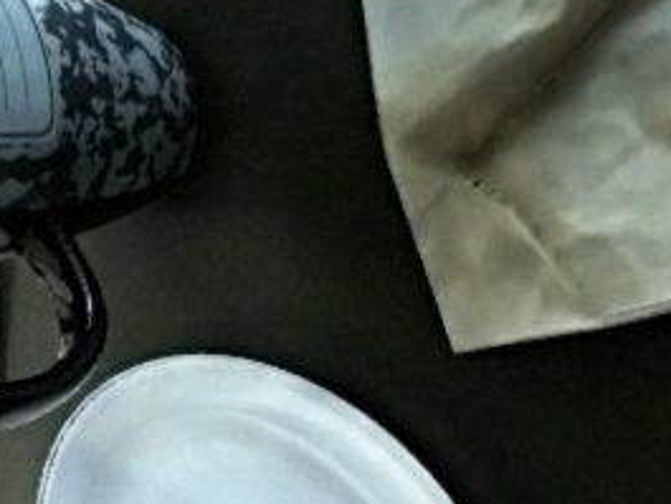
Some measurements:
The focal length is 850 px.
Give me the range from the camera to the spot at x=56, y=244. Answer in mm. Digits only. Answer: 207
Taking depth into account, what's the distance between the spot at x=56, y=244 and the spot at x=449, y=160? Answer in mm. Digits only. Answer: 103
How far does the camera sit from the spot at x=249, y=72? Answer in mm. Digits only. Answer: 266
